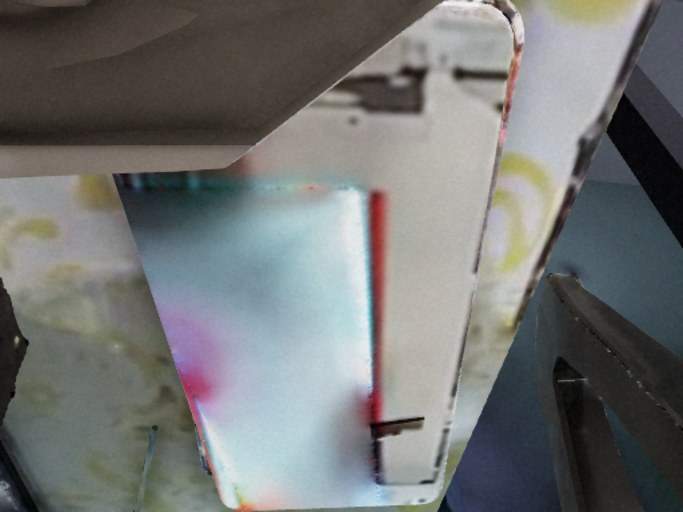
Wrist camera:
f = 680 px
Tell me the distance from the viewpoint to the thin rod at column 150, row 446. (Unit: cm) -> 21.7
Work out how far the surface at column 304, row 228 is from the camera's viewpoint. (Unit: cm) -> 14.6
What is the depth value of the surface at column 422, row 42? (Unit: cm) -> 12.1
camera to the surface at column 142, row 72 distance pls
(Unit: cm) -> 2.4
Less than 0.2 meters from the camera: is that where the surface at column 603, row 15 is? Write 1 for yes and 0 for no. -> 1
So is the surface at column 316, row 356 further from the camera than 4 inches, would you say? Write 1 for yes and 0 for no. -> 1
